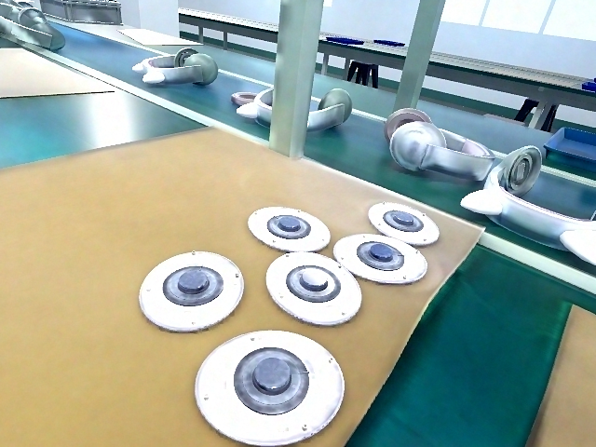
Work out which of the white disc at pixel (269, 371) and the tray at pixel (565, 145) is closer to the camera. white disc
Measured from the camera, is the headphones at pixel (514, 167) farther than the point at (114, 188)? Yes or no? Yes
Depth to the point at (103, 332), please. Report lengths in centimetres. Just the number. 26.5
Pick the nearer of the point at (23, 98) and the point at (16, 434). point at (16, 434)
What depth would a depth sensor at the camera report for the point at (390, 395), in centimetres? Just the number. 25.5
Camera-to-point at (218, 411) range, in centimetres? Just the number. 22.1
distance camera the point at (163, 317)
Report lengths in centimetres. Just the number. 27.9
